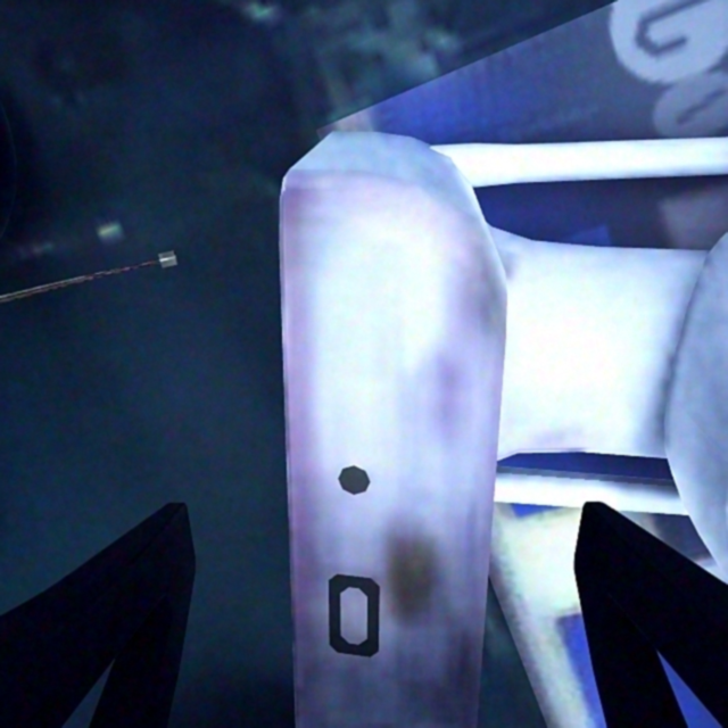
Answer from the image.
the housing at column 375, row 509 distance from lens (m) ... 0.080
pixel column 612, row 534 distance from lens (m) ... 0.100
pixel column 646, row 314 distance from lens (m) ... 0.157
